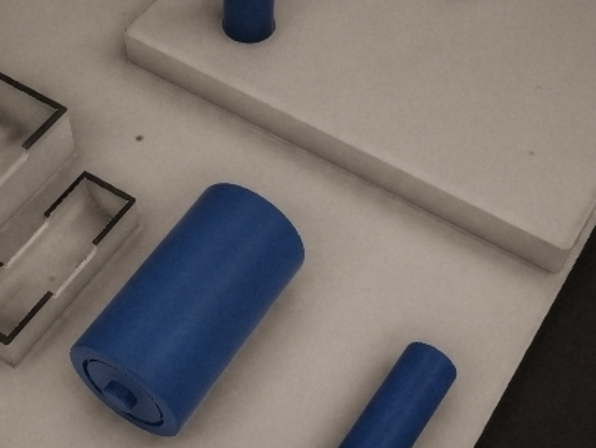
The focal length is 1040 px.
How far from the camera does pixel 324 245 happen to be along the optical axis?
0.30m

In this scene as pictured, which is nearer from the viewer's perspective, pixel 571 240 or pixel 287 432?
pixel 287 432

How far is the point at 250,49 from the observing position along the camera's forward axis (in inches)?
12.66

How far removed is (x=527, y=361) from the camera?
28.6 centimetres

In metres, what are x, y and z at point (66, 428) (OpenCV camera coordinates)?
(-0.058, 0.051, 0.262)

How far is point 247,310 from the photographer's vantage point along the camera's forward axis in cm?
25.7

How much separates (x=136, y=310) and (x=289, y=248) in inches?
1.73

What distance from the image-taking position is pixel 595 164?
0.990ft

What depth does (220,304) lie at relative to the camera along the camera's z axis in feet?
0.82

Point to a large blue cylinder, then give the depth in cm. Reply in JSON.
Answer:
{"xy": [144, 347], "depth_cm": 23.9}

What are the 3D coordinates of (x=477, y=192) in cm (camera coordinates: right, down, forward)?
(5.0, -0.9, 29.4)

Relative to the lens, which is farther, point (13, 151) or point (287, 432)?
point (13, 151)

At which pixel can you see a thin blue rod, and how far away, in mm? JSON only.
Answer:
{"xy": [396, 422], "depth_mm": 252}

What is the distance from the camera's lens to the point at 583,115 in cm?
31.2

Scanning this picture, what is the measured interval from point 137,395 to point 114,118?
106mm

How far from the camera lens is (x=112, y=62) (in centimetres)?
33.5

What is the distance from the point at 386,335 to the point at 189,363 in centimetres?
6.3

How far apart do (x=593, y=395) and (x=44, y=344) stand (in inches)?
5.79

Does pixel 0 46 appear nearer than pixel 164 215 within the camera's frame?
No
